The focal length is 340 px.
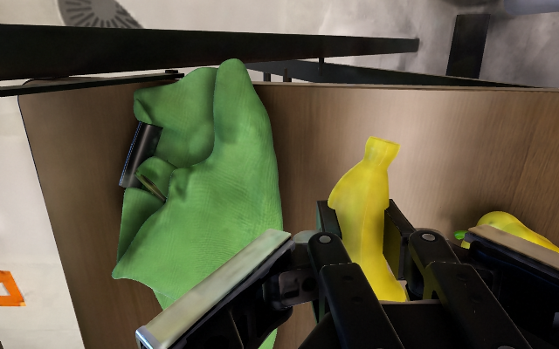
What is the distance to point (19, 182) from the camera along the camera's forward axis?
1.019 m

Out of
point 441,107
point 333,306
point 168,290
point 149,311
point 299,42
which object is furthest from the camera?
point 299,42

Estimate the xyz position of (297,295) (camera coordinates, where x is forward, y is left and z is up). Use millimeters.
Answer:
(121, -6, -43)

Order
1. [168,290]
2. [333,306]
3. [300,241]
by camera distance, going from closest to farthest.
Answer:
[333,306] → [300,241] → [168,290]

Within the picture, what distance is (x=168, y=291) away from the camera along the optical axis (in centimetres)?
24.7

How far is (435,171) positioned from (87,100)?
0.788 ft

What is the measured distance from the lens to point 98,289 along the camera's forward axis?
11.14 inches

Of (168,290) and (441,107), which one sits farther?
(168,290)

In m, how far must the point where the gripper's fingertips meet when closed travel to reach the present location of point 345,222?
0.020

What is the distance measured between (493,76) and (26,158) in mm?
1306

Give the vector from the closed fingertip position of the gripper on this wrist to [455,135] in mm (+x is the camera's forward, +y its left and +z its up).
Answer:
(61, -82, 48)

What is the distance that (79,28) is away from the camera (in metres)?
0.223

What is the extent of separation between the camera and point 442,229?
0.847 feet

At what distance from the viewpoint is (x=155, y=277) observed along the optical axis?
0.226m

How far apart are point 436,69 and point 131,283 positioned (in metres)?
0.877

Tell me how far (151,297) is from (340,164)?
7.51 inches

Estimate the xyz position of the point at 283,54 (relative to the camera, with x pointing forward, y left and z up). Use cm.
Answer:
(40.7, -0.5, 14.3)

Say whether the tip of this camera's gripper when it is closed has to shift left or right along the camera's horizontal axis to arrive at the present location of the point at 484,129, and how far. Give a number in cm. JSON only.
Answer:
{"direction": "right", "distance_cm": 10.1}

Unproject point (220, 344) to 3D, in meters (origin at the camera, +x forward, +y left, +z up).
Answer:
(0.082, 0.014, -0.041)

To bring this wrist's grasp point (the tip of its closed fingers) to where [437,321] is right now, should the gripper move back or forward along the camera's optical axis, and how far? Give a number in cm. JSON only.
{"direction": "back", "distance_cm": 8.2}

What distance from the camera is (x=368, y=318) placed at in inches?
3.13

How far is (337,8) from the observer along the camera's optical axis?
2.732 feet

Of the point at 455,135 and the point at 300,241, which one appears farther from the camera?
the point at 455,135

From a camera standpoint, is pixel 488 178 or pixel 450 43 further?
pixel 450 43

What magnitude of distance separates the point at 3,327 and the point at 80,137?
1.438 metres

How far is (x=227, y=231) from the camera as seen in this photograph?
0.237m

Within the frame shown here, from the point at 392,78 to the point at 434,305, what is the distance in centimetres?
33.4
